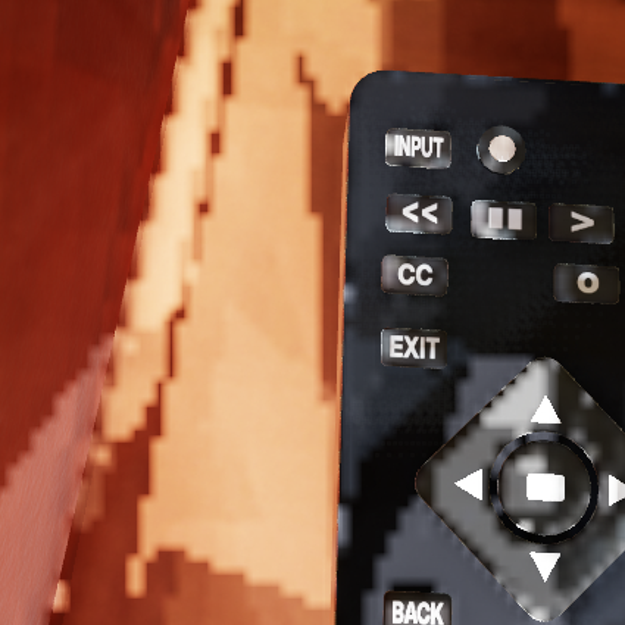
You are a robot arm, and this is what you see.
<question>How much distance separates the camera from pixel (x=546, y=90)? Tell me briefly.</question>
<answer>0.160 m, roughly.</answer>
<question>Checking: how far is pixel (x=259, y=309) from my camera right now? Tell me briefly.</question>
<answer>It's 0.261 m away.</answer>
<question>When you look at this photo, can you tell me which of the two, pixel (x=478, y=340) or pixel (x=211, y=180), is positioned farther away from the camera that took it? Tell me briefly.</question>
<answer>Pixel (x=211, y=180), by depth.</answer>
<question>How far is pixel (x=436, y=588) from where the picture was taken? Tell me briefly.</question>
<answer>Looks like 0.150 m.</answer>
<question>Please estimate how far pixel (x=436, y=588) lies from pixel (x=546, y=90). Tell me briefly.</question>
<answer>I get 0.062 m.</answer>
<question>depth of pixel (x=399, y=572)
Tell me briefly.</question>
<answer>Pixel (x=399, y=572) sits about 0.151 m away.</answer>
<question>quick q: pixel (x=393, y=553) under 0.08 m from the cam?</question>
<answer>no</answer>
